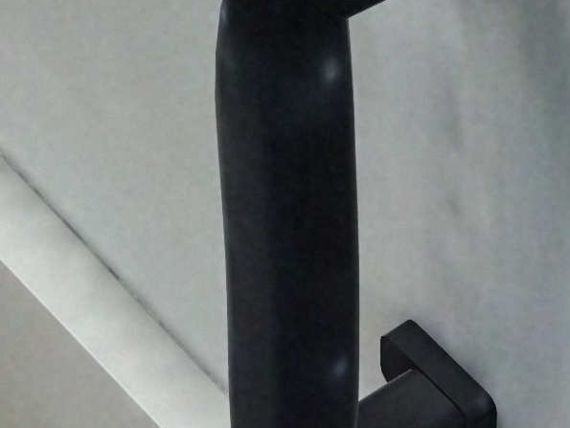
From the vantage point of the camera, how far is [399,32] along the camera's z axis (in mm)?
840

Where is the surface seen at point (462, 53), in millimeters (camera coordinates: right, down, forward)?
(38, -35, 820)

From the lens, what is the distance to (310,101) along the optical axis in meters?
0.768

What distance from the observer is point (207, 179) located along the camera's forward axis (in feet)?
3.185

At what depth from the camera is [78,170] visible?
3.424ft

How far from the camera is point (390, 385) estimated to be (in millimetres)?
898

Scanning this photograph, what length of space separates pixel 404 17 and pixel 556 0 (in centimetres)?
6.7

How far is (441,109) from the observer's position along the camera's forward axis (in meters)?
0.842

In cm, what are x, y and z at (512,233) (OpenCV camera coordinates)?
(5.0, 0.4, 84.1)

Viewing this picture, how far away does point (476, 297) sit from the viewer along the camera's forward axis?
0.872 m

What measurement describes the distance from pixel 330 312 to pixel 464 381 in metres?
0.084

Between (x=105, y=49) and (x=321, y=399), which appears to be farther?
(x=105, y=49)

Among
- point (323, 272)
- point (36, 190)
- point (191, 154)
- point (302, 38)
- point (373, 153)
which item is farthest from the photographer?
point (36, 190)

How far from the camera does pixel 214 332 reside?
40.02 inches

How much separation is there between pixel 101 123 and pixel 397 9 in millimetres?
193

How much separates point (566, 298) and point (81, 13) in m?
0.204

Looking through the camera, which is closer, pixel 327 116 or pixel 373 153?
pixel 327 116

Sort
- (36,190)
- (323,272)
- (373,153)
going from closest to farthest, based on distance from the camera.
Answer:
(323,272) < (373,153) < (36,190)

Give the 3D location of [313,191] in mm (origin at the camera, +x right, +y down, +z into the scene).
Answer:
(6, -5, 786)

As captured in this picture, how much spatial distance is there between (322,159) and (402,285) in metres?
0.126

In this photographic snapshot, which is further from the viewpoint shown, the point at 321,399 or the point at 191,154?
the point at 191,154

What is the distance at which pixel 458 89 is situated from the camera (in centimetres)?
83.0

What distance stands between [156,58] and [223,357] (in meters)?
0.099
